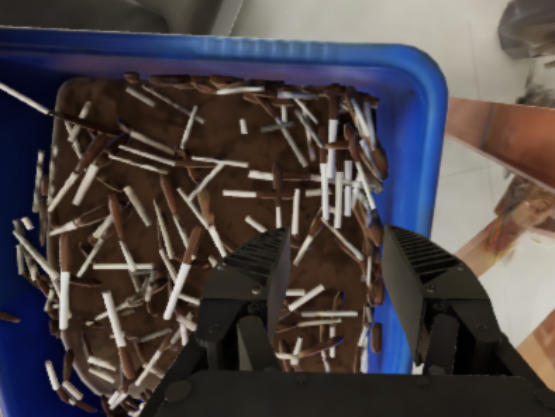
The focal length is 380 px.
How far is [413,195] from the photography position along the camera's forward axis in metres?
0.211

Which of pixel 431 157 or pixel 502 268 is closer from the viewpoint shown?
pixel 431 157

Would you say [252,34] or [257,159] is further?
[252,34]

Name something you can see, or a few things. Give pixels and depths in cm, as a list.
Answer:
- brown white stick (121,350): 27.3 cm

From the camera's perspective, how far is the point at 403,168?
22.7cm

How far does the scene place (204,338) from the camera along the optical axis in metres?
0.110

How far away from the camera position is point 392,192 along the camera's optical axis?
0.251m

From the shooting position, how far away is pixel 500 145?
0.337 m

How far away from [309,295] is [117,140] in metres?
0.165

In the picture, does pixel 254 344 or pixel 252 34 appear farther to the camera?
pixel 252 34

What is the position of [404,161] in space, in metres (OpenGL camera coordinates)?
(0.079, 0.029, -0.224)

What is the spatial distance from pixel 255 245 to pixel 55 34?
14.9cm

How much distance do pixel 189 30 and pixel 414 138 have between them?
584mm

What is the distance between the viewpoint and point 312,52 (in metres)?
0.188

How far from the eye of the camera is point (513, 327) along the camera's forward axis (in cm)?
99.5

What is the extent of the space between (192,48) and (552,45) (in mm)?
590

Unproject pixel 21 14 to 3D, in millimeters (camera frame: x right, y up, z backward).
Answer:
(-229, 177, -372)

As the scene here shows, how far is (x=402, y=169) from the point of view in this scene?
230 millimetres
